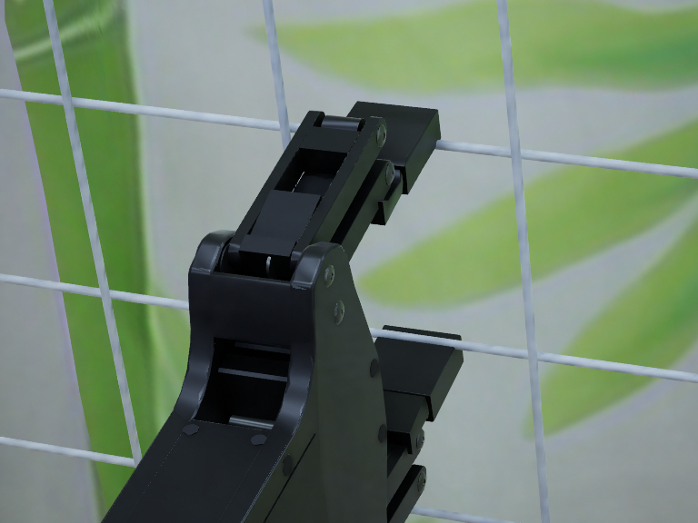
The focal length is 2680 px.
From the camera's point of view, is the white wire grid panel located at (114, 459) or point (245, 377) farther away? Return JSON.
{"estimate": "white wire grid panel located at (114, 459)"}

Find the depth of point (325, 356). Use cm. Roughly is fine. Return JSON.
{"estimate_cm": 49}

From the viewpoint of this shot, is point (321, 135) under 85 centimeters away? Return JSON.
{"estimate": true}

Camera-to-point (292, 488) range in cm? Roughly is fine. Return JSON.
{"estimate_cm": 48}

Estimate the camera's range to point (518, 170). Use cm. Roughly is fine. Return JSON.
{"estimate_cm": 54}

Give the 3D distance separating point (183, 434) and the white wire grid panel located at (114, 459). Use cm. Roughly is fine. Return JSON.
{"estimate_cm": 15}

